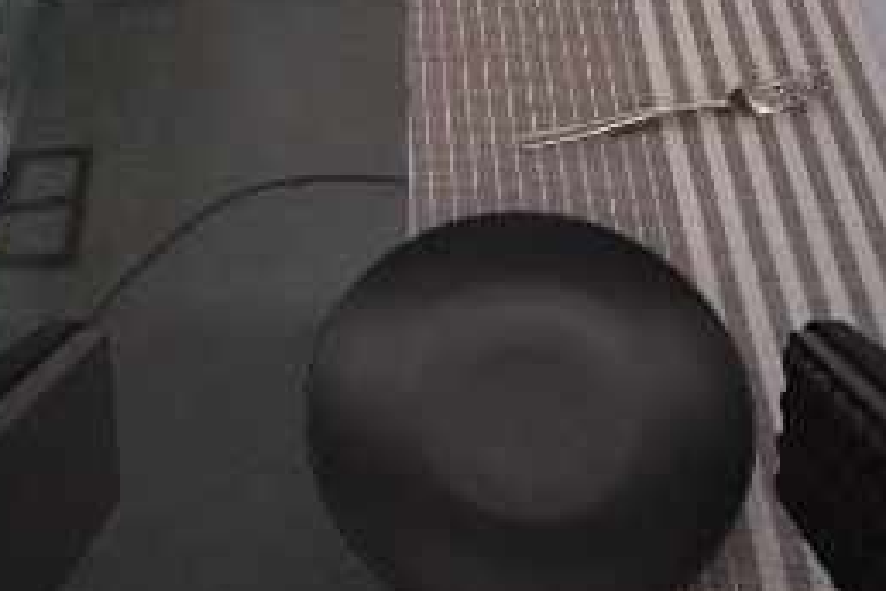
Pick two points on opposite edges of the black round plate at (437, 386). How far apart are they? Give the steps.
Actual size ≈ 20.6 cm
Edges: (305, 424), (755, 424)
Size in pixels = 755 - 305 = 450 px
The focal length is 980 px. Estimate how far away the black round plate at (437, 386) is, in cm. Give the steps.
Depth = focal length * actual size / size in pixels = 980 * 20.6 / 450 = 44.9 cm
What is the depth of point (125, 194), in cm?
129.6
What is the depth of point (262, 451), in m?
1.096
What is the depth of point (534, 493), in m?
0.443
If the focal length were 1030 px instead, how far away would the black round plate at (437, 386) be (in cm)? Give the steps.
Depth = focal length * actual size / size in pixels = 1030 * 20.6 / 450 = 47.2 cm
